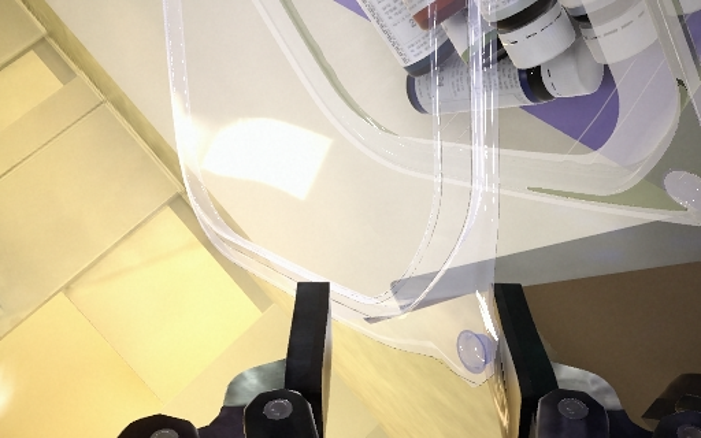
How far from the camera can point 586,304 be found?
196.4 cm

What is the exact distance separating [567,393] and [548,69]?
16.1cm

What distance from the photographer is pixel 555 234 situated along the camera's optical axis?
392 mm

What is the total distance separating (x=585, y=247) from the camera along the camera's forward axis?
1.261 feet

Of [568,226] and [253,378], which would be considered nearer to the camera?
[253,378]

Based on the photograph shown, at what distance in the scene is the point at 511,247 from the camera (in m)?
0.438

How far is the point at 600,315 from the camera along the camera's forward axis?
1948mm

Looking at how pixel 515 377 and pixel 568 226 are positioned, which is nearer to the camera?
pixel 515 377

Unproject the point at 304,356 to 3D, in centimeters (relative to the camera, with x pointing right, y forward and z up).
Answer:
(-0.9, 14.7, -2.7)

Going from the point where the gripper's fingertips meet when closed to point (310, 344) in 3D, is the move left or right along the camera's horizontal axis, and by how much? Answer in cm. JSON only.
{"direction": "left", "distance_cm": 2.1}

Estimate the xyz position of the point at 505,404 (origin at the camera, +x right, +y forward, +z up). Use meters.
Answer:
(0.032, 0.155, -0.038)

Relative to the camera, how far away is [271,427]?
0.421ft

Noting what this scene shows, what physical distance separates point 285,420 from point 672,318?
175.3 cm

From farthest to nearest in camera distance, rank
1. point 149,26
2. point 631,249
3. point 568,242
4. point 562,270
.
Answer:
point 149,26 → point 562,270 → point 568,242 → point 631,249

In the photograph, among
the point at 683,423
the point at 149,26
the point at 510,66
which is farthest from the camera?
the point at 149,26

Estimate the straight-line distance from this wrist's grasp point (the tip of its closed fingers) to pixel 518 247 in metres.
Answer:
0.267

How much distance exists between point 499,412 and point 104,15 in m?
0.699

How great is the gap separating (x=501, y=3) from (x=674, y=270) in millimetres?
1507

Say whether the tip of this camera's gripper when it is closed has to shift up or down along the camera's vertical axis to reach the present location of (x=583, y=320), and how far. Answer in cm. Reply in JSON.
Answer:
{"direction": "down", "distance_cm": 25.0}

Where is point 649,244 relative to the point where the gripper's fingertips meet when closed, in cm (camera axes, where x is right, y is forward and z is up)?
(12.3, 17.0, 1.1)

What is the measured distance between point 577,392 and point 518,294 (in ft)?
0.111

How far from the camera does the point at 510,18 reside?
0.233 meters

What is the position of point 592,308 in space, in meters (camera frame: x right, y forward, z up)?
(0.620, 1.956, -0.230)

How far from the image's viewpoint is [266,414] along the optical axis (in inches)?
5.16

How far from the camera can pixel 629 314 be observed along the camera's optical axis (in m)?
1.839

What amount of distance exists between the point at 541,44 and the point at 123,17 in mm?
562
